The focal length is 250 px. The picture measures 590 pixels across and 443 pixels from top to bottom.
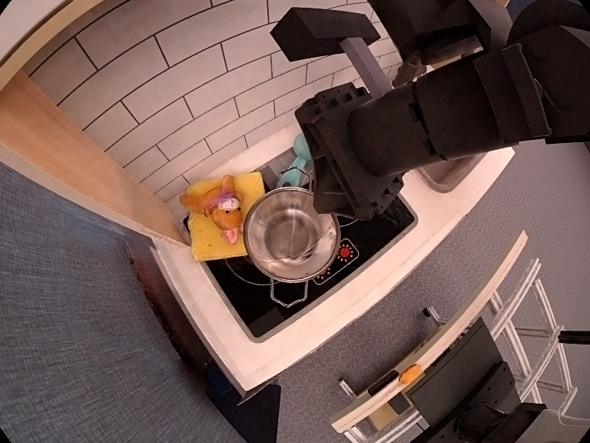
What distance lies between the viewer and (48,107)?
97 mm

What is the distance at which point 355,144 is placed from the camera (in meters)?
0.156

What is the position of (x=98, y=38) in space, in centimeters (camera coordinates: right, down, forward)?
(-13.3, -12.5, 9.7)

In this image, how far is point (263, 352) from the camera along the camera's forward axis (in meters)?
0.276

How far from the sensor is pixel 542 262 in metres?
0.946

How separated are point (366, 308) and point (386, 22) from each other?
29.6 centimetres

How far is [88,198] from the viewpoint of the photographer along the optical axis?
0.408 ft

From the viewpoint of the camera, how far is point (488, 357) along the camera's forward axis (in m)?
0.260

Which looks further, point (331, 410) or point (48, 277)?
point (331, 410)

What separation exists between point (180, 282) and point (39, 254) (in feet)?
0.607

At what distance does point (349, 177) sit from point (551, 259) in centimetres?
178.7

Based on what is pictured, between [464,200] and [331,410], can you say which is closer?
[464,200]

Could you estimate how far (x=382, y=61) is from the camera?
1.102 ft

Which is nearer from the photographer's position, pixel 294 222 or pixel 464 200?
pixel 294 222

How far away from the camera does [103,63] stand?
0.380ft

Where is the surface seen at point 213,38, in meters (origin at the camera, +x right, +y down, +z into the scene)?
(-0.069, -0.155, 0.162)

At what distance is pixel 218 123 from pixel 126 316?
274 mm
